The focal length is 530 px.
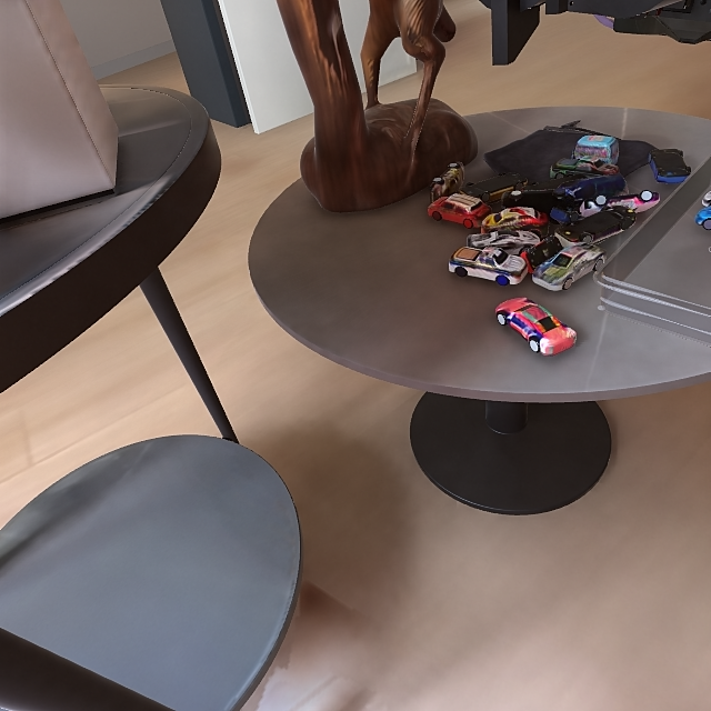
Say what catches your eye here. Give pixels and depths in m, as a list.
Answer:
- red toy wagon [448, 208]: 0.547 m
- reddish-brown statue [388, 143]: 0.584 m

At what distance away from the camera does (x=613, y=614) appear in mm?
605

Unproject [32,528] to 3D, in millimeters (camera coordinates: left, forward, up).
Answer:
(397, 648, -212)

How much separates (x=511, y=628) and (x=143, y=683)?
1.304 feet

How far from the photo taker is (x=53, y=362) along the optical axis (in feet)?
3.843

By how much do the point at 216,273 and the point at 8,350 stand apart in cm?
122.2

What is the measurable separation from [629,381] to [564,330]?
55 millimetres

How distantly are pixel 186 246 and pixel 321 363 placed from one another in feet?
2.365

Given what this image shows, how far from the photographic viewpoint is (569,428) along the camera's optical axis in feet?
2.583

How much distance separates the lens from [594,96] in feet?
6.218

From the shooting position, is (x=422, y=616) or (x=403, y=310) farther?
(x=422, y=616)

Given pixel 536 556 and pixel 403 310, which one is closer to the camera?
pixel 403 310

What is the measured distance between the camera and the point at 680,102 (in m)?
1.721

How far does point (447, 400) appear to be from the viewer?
871mm

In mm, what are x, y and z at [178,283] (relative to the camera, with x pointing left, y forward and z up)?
(454, 1350, 184)

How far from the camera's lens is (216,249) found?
1.462 meters

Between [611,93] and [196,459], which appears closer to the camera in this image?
[196,459]

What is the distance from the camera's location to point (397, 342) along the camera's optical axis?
42.3 centimetres
